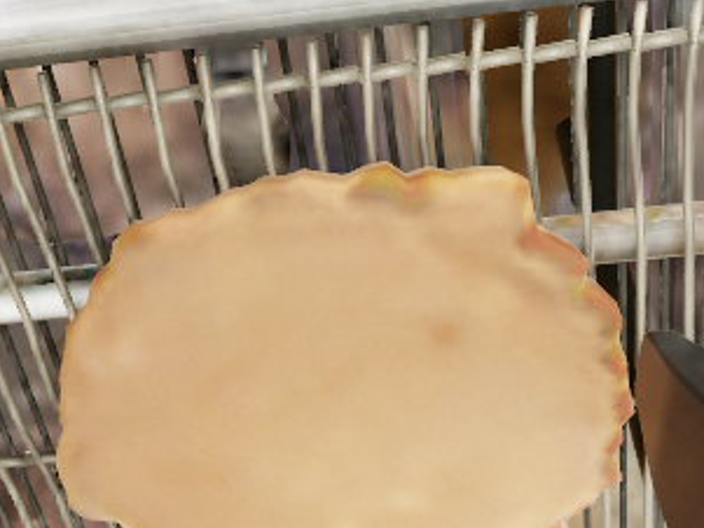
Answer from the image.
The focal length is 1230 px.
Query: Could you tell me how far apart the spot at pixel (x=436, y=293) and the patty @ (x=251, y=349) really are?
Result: ~2.9 centimetres
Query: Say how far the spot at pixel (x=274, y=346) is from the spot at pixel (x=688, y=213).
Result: ~6.4 centimetres
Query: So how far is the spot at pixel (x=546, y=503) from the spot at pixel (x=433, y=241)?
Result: ~5.7 centimetres
